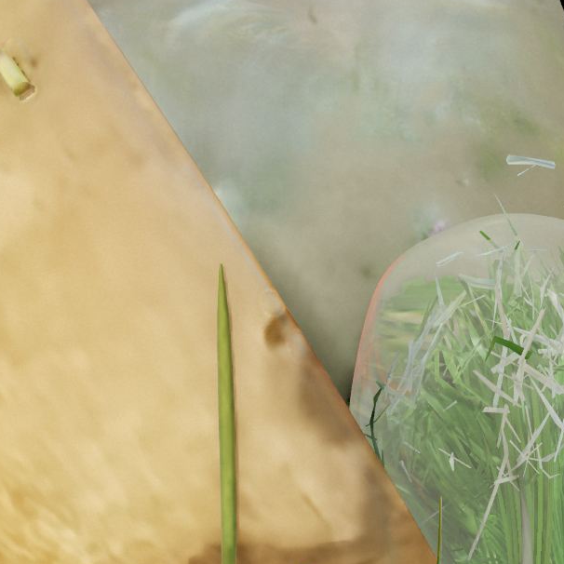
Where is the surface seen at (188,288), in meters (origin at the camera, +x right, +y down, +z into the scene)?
(-0.026, 0.002, 0.118)

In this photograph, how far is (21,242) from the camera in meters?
0.114

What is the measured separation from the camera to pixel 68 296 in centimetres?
11.4

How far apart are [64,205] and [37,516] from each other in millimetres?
99

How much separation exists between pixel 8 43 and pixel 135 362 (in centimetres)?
12.9

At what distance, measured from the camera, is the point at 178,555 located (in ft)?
0.355

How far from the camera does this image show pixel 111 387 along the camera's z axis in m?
0.112

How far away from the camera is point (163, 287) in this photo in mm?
117

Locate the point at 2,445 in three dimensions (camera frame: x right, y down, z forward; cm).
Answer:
(-8.6, 5.1, 10.5)

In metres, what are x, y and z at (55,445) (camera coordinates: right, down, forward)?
(-0.067, 0.049, 0.108)

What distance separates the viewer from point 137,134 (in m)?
0.122

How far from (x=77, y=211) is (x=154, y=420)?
2.59 inches

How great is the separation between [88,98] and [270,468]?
5.08 inches

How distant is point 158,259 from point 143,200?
0.018 metres

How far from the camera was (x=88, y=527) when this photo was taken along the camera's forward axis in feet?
0.347

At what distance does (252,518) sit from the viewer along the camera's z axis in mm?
112

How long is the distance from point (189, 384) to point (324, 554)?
0.068m

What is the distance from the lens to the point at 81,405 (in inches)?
4.35
